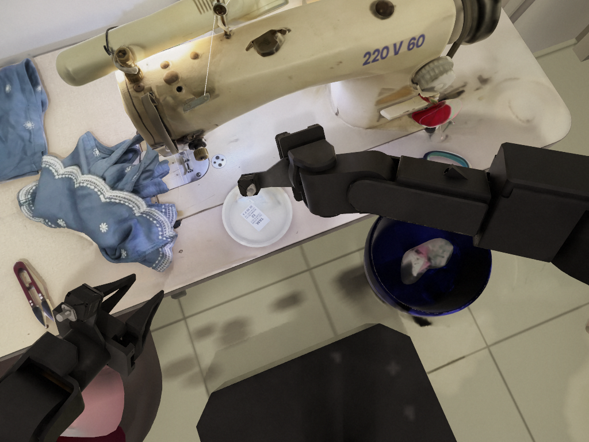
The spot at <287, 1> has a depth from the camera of forty-six centimetres.
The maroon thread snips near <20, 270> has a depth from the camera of sixty-one centimetres.
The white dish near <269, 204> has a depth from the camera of sixty-five centimetres.
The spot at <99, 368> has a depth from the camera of forty-five centimetres.
